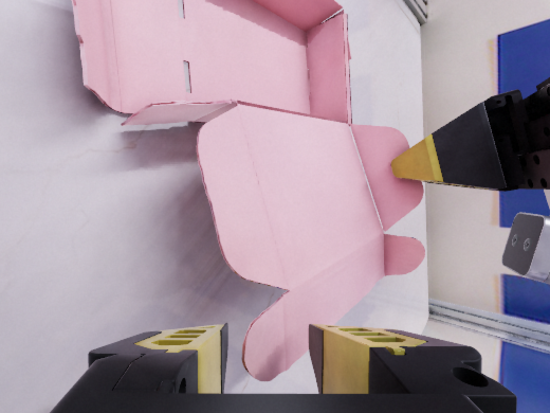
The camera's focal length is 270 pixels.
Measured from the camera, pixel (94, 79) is 10 centimetres away.
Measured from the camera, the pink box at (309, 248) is 16 centimetres away.
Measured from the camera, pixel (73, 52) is 11 centimetres away.
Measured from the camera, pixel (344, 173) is 22 centimetres away.
